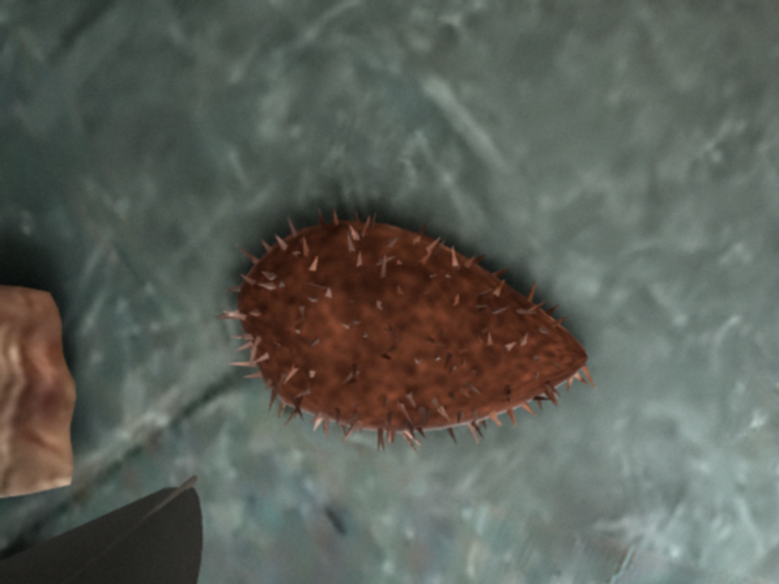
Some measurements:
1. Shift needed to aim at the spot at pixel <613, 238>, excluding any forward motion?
0.4 in right, then 0.2 in up
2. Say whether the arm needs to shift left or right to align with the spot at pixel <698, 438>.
Right
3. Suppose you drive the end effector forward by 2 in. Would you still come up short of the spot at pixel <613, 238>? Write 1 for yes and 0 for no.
1
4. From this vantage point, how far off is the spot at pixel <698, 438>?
Around 6.0 in
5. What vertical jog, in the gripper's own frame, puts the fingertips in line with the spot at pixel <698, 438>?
0.8 in down
